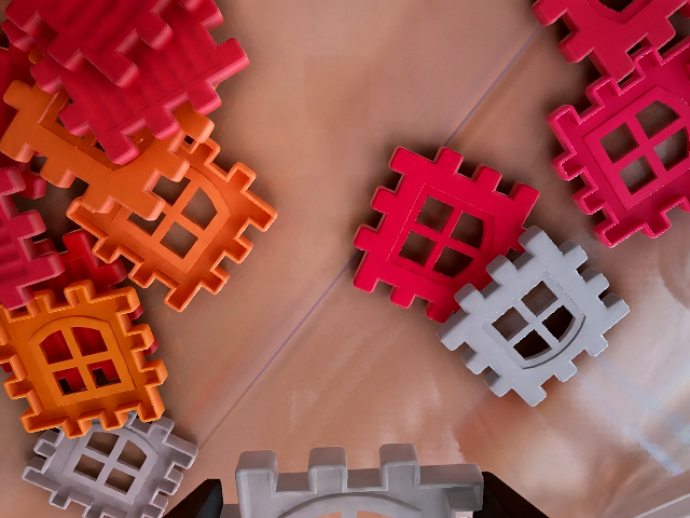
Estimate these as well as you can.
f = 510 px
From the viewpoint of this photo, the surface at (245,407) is 19 centimeters away.
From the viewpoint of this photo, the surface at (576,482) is 21 centimeters away.
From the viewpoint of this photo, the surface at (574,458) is 20 centimeters away.
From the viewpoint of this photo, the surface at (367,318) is 18 centimeters away.
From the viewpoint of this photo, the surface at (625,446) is 20 centimeters away.
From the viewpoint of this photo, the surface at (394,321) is 18 centimeters away.
